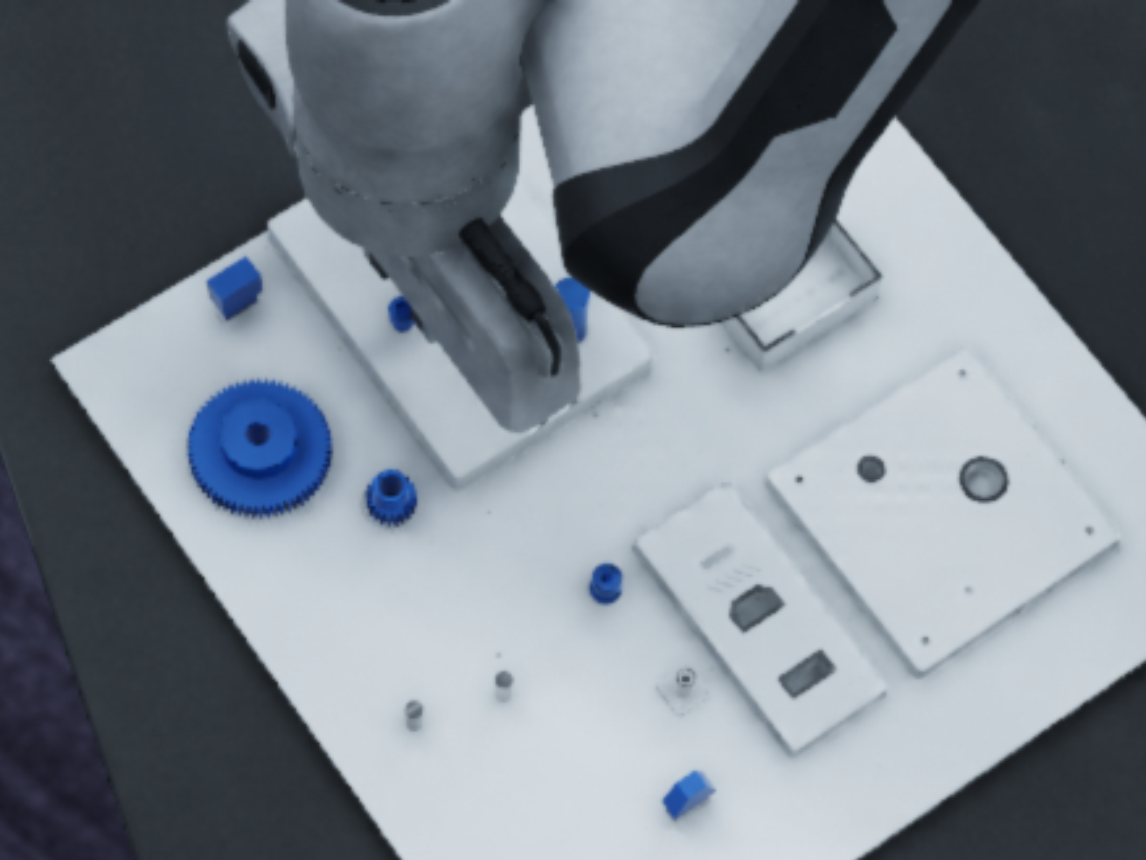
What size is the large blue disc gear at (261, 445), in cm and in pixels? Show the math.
True size ≈ 6.2 cm
Opposite edges: (209, 498), (309, 398)
Size in the image = √((309 − 209)² + (498 − 398)²) = 141 px
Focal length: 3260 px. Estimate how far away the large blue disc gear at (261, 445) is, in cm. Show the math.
Distance = focal length × true size ÷ size in the image = 3260 × 6.2 ÷ 141 = 143.3 cm
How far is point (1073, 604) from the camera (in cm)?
141.0
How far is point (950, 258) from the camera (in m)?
1.474
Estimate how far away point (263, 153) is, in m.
1.489
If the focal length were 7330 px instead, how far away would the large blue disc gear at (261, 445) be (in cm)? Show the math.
Distance = focal length × true size ÷ size in the image = 7330 × 6.2 ÷ 141 = 322.3 cm
